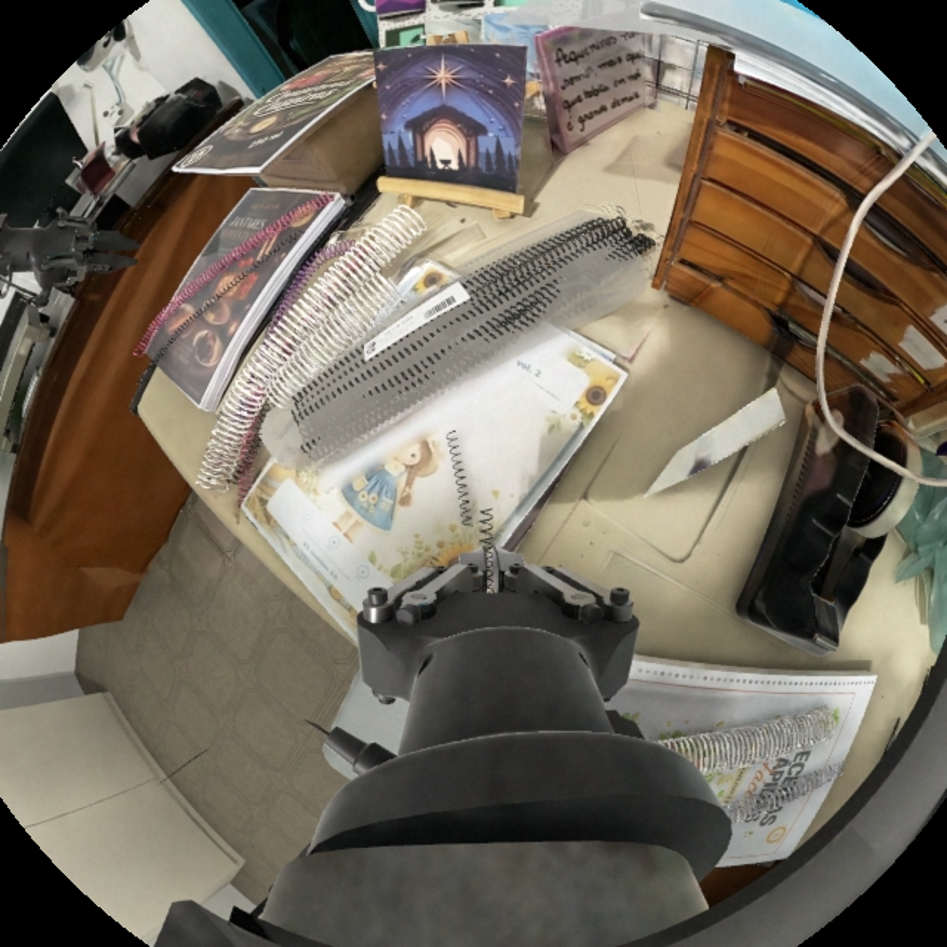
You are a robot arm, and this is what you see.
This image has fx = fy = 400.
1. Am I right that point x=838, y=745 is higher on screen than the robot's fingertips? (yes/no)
No.
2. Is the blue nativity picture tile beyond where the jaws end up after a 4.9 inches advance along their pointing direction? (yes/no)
No
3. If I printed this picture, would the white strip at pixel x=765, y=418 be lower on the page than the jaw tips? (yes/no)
No.
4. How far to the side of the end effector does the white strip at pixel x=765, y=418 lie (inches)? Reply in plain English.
The left-right offset of the white strip with respect to the end effector is 8.0 inches right.
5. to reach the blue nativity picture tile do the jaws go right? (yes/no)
No
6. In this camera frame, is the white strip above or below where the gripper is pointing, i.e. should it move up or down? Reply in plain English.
In the camera picture, the vertical way to aim at the white strip is up.
